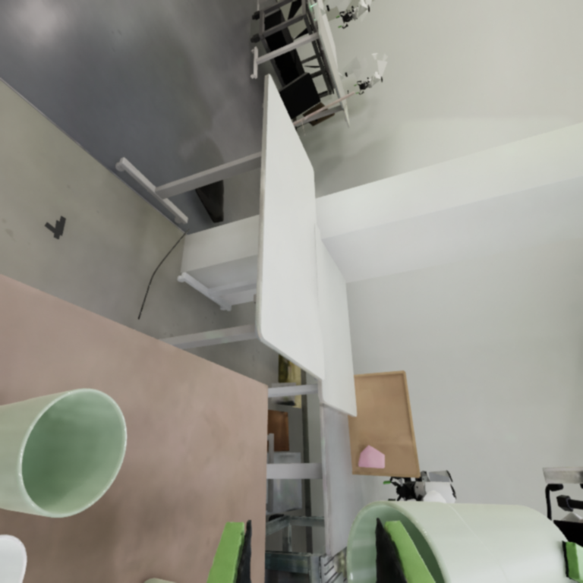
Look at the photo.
lateral offset of the green cup near <74, 445> from the gripper fingers in mm? Answer: 204 mm left to line up with the green cup near <74, 445>.
How far ahead, along the approach direction, is the green cup near <74, 445> from the gripper fingers in mm? Answer: About 205 mm.
How far ahead of the fingertips is pixel <70, 402>, measured along the gripper's pointing direction in mm? Answer: That'd be 187 mm.
How far is pixel <448, 573> in front of your fingers, counting only the gripper's forward direction in mm? Answer: Approx. 79 mm.
Should the end effector go left or right so it's aligned with pixel <80, 417>? Answer: That's left.
In this picture, how far from the camera is pixel <80, 417> in mm? Answer: It's roughly 316 mm from the lens.
